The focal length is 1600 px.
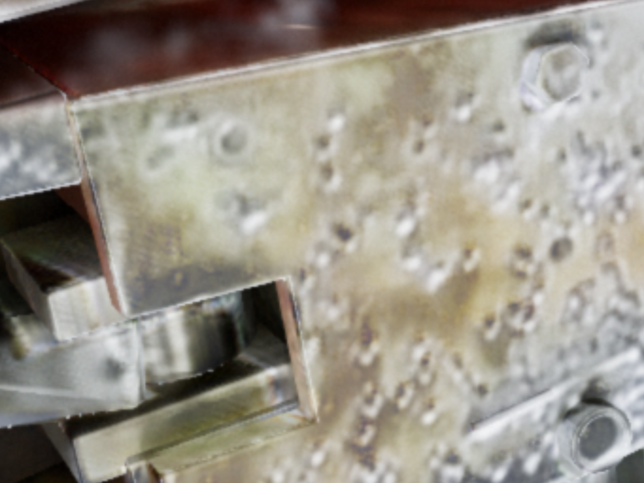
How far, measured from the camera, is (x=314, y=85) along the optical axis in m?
0.424

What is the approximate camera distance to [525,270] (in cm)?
46.9

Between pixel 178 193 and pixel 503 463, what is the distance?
0.459 ft

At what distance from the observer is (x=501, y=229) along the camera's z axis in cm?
46.1

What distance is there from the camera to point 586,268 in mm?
477

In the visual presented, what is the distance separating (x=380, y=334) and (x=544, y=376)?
5.9cm

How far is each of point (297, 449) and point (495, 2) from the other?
140 mm

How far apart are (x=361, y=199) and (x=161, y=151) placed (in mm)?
60

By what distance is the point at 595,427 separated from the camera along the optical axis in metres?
0.487

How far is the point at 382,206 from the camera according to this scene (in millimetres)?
443

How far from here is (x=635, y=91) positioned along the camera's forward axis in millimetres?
467

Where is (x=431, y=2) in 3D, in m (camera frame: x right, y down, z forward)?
(0.032, -0.070, 0.470)

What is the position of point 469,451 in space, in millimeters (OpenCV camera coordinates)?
(44, 63, 479)

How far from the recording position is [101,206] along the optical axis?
1.342 feet

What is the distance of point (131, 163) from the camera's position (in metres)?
0.409

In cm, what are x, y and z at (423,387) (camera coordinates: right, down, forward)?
(3.0, 4.2, 46.6)

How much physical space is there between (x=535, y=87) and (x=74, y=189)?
0.131m
